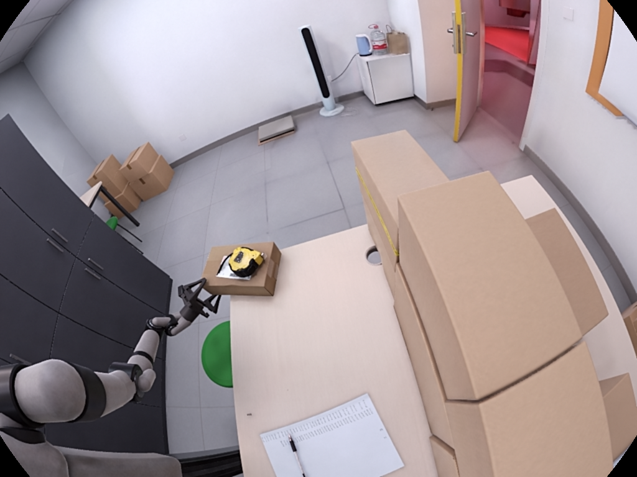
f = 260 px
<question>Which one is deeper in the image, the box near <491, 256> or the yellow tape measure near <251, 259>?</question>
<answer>The yellow tape measure</answer>
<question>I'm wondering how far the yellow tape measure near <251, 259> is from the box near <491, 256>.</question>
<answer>Around 603 mm</answer>
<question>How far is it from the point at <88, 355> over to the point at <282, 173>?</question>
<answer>Around 2084 mm</answer>
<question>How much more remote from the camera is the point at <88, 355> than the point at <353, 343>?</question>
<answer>Around 265 mm</answer>
